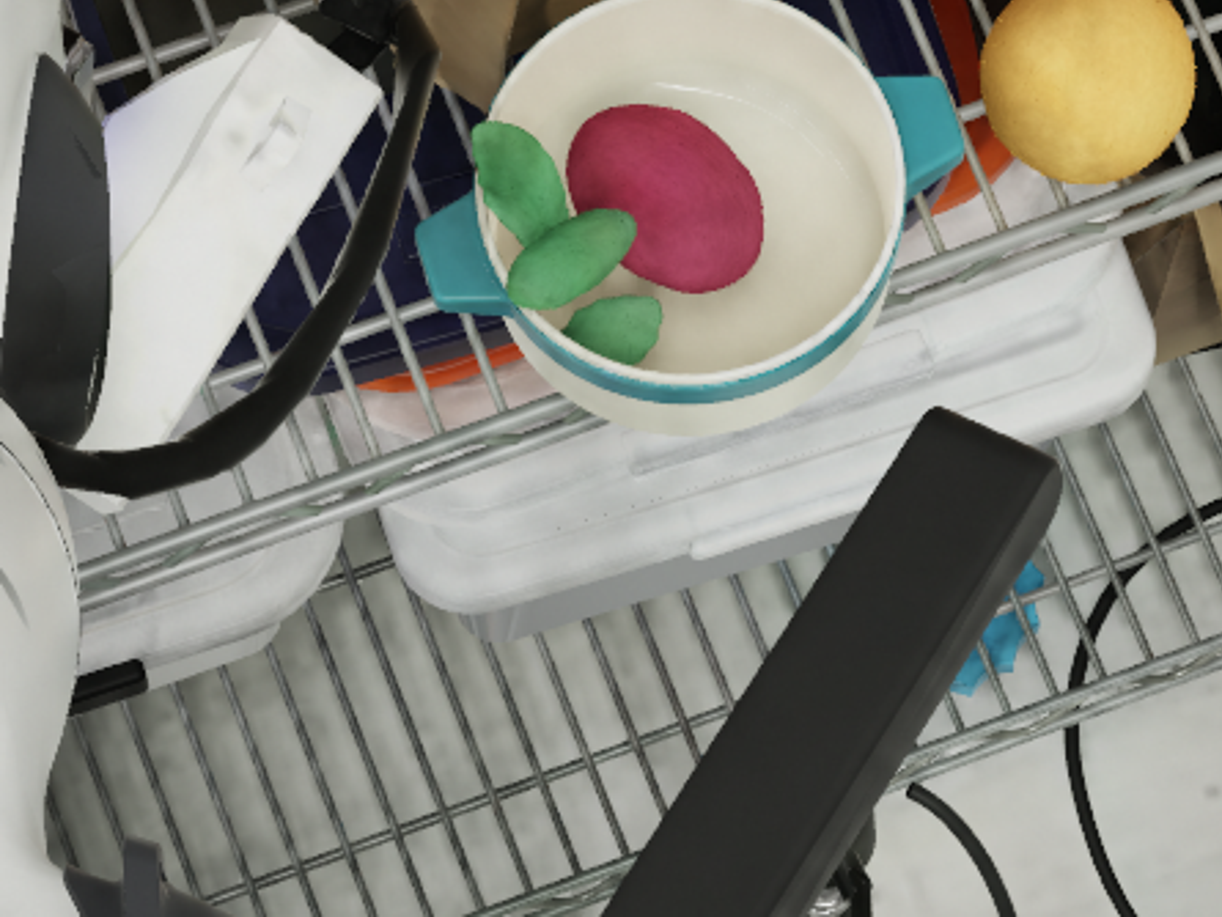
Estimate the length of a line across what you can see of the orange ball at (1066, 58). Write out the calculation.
Actual size ≈ 6.3 cm
Edges: (1000, 14), (1177, 133)
Size in the image = √((1177 − 1000)² + (133 − 14)²) = 213 px
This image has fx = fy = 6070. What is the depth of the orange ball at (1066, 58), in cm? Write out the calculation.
Depth = focal length × actual size / size in the image = 6070 × 6.3 / 213 = 179.5 cm
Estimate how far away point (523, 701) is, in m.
2.532
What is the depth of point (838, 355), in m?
1.771
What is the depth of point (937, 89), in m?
1.774
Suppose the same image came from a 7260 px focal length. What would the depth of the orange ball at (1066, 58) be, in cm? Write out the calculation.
Depth = focal length × actual size / size in the image = 7260 × 6.3 / 213 = 214.7 cm
